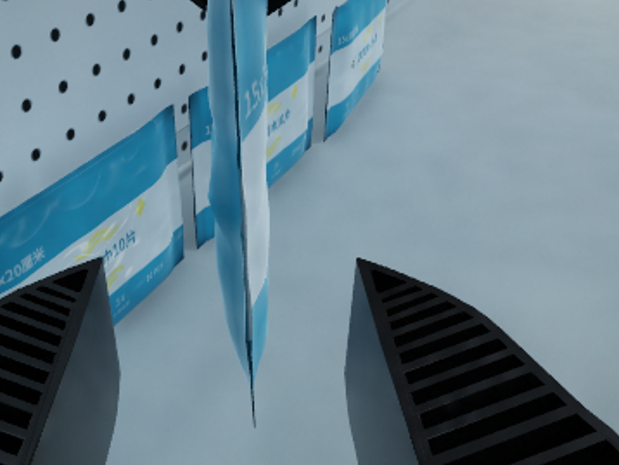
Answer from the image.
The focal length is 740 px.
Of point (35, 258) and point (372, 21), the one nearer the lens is point (35, 258).
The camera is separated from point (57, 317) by 9.2 centimeters.
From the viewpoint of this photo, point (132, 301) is 33.0 centimeters away.
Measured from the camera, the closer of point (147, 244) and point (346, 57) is point (147, 244).
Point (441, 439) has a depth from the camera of 8.1 centimeters.
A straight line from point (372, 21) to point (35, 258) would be 32.9 centimeters long.
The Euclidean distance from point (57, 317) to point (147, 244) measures 24.0 centimeters.
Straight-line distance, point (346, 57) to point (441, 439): 41.7 centimeters.
